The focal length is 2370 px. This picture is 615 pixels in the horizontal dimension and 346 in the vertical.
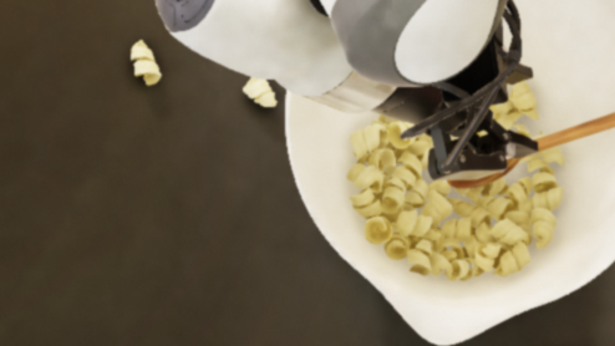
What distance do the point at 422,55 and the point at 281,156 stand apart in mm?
482

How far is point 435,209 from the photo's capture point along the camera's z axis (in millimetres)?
1825

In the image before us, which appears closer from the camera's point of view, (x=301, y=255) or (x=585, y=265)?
(x=585, y=265)

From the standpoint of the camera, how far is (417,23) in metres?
1.377

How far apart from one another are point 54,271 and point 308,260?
0.643 feet

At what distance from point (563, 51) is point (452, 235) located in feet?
0.541

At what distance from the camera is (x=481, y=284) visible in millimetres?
1805

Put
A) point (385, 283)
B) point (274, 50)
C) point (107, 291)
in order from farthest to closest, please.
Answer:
point (107, 291) > point (385, 283) > point (274, 50)

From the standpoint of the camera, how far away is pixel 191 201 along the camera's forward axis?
1846 millimetres

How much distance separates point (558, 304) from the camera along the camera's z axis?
1827 millimetres

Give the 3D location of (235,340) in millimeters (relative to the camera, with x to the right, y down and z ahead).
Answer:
(-55, 128, 1811)

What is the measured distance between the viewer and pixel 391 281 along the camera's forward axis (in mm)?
1741

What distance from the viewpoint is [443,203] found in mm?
1824

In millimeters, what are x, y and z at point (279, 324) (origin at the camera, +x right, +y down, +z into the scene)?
(-22, 116, 1816)

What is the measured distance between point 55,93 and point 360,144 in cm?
25.0

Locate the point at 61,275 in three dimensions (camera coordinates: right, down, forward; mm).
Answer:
(-189, 79, 1824)

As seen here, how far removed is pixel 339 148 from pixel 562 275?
0.202 m

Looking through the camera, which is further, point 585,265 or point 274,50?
point 585,265

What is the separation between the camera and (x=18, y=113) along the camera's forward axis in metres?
1.865

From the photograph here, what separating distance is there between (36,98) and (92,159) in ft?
0.223

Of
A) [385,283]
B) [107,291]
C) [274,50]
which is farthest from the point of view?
[107,291]

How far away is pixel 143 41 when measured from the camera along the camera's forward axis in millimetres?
1888

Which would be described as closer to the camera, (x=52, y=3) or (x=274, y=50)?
(x=274, y=50)
